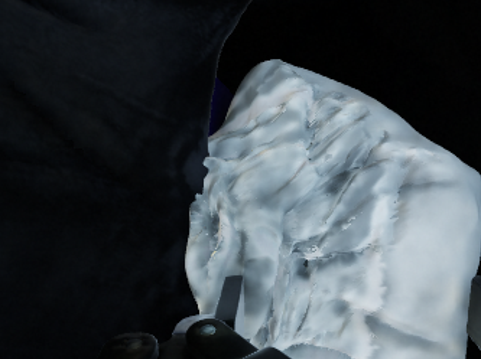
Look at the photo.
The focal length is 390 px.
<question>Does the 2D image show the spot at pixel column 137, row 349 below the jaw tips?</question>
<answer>Yes.</answer>
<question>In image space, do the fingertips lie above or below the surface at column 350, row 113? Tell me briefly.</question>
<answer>In the 2D image, the fingertips are below the surface at column 350, row 113.</answer>
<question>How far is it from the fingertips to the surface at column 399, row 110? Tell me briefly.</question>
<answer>13.1 cm.</answer>
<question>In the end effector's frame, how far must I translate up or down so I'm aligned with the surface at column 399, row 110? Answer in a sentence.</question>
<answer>The TCP, moving up or down in the gripper frame to center on the surface at column 399, row 110, needs to go 6.9 cm up.</answer>
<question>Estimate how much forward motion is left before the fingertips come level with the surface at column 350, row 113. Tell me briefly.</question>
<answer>About 1.4 cm along the axis.</answer>
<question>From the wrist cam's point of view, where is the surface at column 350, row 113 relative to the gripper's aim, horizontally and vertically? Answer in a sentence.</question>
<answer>The move is 0.1 cm right and 7.0 cm up.</answer>
